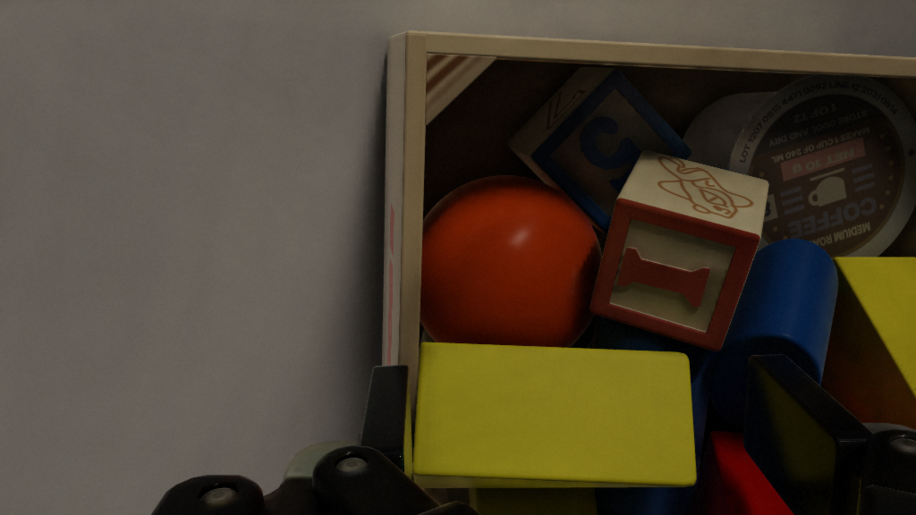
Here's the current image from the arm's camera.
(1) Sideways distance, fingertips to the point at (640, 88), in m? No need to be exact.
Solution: right by 0.03 metres
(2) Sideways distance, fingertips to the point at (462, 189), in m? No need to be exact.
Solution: left by 0.02 metres
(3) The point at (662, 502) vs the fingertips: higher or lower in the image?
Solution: lower
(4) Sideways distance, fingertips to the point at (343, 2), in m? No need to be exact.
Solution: left by 0.05 metres
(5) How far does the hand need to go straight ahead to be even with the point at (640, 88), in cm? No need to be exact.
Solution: approximately 7 centimetres
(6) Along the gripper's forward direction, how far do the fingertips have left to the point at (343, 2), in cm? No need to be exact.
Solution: approximately 7 centimetres
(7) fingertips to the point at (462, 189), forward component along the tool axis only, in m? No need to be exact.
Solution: approximately 0.04 metres
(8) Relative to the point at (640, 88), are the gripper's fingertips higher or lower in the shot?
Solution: lower
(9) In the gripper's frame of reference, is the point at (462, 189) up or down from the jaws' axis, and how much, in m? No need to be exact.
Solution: up by 0.04 metres
